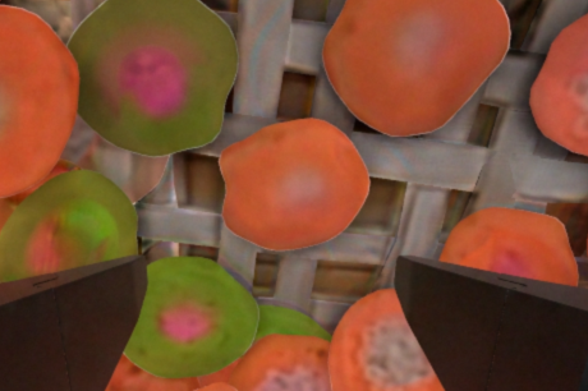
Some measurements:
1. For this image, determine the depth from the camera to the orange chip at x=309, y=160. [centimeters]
19.5
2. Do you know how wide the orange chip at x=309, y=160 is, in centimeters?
6.0
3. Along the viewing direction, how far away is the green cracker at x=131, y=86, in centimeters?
17.8
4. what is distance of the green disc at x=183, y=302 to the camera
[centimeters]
21.7
